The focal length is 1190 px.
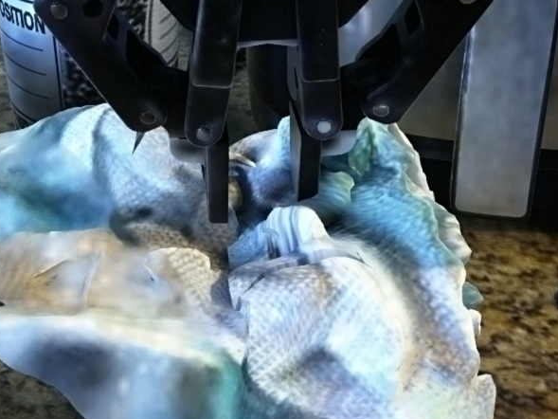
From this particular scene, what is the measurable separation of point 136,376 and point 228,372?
2.8 cm

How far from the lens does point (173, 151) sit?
0.39 m

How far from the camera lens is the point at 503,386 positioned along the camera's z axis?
0.50 metres

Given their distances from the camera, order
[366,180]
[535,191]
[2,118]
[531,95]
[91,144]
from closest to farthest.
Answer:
[366,180] < [91,144] < [531,95] < [535,191] < [2,118]

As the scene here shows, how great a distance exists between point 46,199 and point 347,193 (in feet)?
0.38

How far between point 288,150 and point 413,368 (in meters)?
0.10

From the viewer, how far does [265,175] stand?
0.42 meters

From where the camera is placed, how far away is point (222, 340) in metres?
0.37

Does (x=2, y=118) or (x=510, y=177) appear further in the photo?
(x=2, y=118)

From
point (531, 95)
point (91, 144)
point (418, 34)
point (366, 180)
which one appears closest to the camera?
point (418, 34)

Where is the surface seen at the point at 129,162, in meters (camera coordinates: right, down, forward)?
(-0.054, -0.017, 0.428)

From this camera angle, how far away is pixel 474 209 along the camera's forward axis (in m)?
0.50

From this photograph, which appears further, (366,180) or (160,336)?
(366,180)

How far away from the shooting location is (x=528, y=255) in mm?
574

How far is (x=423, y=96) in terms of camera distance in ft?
1.77

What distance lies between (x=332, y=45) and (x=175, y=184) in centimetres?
9.9

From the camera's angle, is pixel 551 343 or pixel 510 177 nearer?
pixel 510 177

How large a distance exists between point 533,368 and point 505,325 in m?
0.03

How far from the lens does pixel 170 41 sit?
557mm

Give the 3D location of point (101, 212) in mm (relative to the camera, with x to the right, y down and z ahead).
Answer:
(-63, 1, 425)

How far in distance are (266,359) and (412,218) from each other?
6.8cm

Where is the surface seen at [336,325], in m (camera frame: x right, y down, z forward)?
(0.018, 0.036, 0.372)

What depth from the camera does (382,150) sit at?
410 mm
